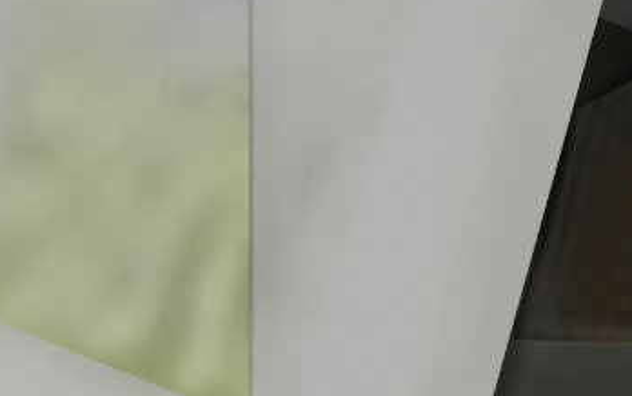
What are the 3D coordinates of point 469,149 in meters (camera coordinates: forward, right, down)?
(0.179, 0.033, -0.011)

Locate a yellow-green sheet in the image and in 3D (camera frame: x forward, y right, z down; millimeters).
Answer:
(31, 100), at (157, -58, -20)

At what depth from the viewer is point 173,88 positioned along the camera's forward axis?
0.16 metres

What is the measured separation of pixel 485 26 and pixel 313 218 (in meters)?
0.06

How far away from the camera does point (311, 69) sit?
6.85 inches

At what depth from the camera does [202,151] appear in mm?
163

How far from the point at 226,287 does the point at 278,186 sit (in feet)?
0.08

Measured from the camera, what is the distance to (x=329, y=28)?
17.7 centimetres

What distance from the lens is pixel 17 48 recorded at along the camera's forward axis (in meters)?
0.16

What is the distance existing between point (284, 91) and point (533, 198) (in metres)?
0.06

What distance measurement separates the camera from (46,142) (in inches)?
6.15

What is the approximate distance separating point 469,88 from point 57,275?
0.10 m

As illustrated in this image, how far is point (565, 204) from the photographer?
962 millimetres

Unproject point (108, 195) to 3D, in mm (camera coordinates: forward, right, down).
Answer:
(157, -42, 0)

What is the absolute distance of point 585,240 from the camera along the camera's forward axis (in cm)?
88.8
